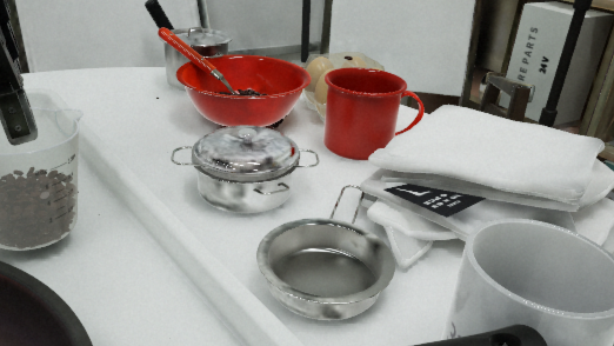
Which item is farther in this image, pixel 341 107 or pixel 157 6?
pixel 157 6

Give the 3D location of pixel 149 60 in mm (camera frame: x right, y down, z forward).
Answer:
(-388, -277, 1307)

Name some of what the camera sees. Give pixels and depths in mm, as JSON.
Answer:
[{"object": "small steel pan", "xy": [311, 280], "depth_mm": 402}, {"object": "round metal kitchenware", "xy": [266, 145], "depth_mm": 483}, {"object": "metal cookware", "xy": [188, 38], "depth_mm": 727}, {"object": "folded towels", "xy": [451, 134], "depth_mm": 501}, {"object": "red mug", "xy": [365, 111], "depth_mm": 556}, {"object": "plastic measuring cup", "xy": [44, 205], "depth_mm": 371}]

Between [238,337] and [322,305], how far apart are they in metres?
0.06

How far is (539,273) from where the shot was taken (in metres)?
0.32

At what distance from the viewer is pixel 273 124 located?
64.1cm

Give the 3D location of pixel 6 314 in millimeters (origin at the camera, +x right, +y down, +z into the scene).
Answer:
(-173, 82, 304)

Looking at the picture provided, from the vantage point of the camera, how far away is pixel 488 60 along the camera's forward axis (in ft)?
6.39

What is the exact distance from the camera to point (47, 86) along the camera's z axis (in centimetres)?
72.3

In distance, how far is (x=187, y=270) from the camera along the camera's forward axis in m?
0.38

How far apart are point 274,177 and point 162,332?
171 millimetres

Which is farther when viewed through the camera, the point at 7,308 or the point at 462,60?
the point at 462,60

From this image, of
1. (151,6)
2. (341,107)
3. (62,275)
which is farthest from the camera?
(151,6)

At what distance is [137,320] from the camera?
0.35 metres

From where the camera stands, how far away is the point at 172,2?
1.30 meters

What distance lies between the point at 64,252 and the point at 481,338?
12.40 inches

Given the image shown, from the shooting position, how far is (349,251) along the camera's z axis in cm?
43.2

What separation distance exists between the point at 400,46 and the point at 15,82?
131.9 cm
